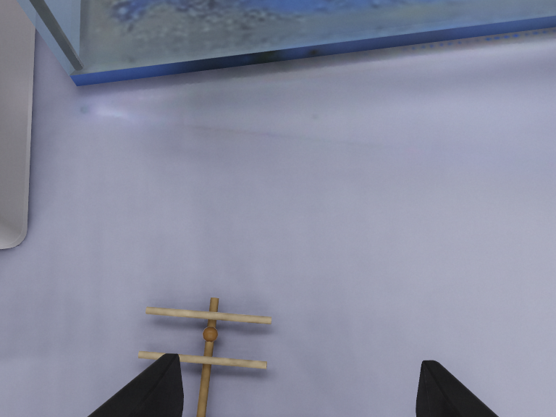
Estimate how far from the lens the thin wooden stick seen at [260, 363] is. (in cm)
About 16.8 centimeters.

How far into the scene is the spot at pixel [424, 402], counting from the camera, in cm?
About 10.6 centimeters.

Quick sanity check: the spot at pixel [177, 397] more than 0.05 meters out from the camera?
Yes.

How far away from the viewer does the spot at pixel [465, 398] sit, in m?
About 0.089 meters.

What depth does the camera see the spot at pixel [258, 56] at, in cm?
About 20.2 centimeters.

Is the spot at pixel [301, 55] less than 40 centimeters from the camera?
Yes.

